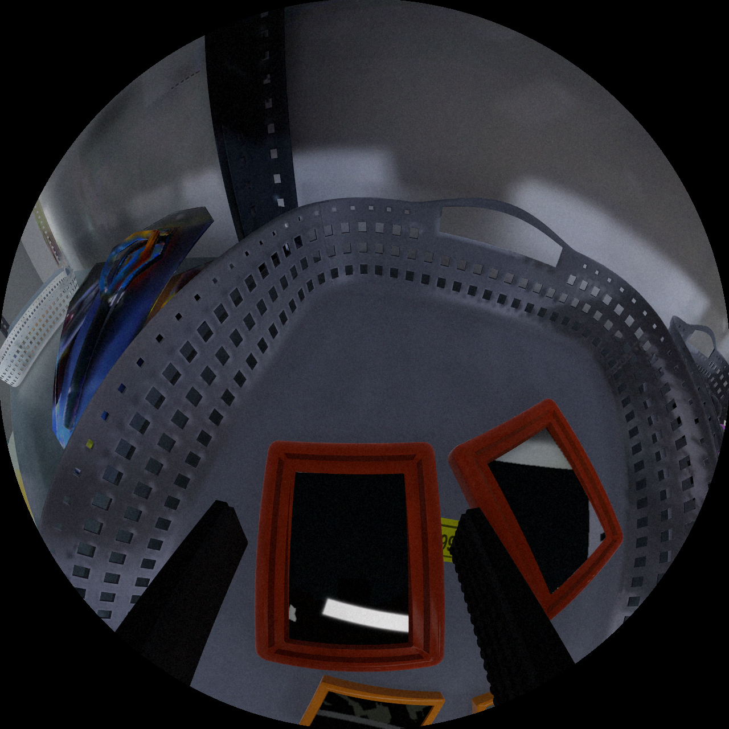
Operator: What is the two-direction offset between the gripper axis and the point at x=424, y=411 (centimetres)?
Robot: 3.8 cm to the right and 1.8 cm up.
Operator: Tell me whether the point at x=311, y=271 is left or right of the end effector.
Robot: Left, as far as I can tell.
Operator: how far do I still have to push forward to be even with the point at x=424, y=411
Report lengths in centimetres.
Robot: The point at x=424, y=411: 5.4 cm.
Operator: From the fingertips, how far forward (along the gripper axis) is the point at x=556, y=486 (centimetres)?
Robot: 0.7 cm forward.
Operator: What is the remaining forward travel for the fingers to reach the point at x=311, y=271 (centimetres)?
Robot: 10.8 cm or so.
Operator: vertical offset of the point at x=556, y=486 from the tool axis in the gripper's own frame (centimetres)?
Robot: Target offset 0.8 cm down.
Operator: Which direction, left or right, aligns the end effector with the point at x=556, y=486?
Robot: Right, that's it.
